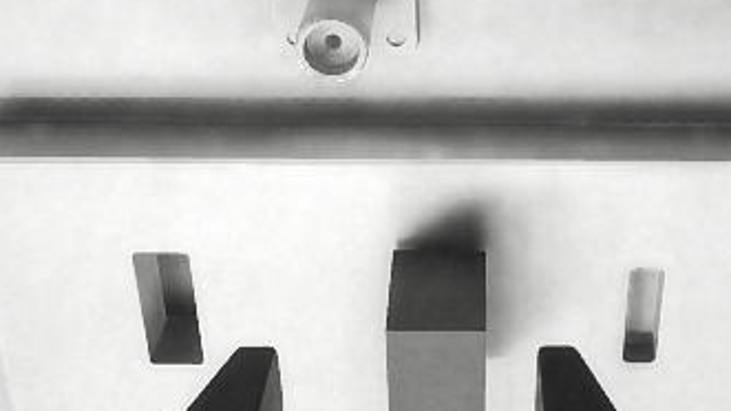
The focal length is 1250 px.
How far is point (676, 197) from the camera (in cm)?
16.0
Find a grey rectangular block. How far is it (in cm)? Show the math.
Position in the image: (436, 330)
Edge pixels: (387, 352), (485, 352)
Apparent size = 485 − 387 = 98 px
Real size ≈ 1.2 cm
Depth = focal length × real size / apparent size = 1250 × 1.2 / 98 = 15.3 cm
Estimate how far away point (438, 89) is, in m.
0.161
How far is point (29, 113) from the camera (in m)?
0.163
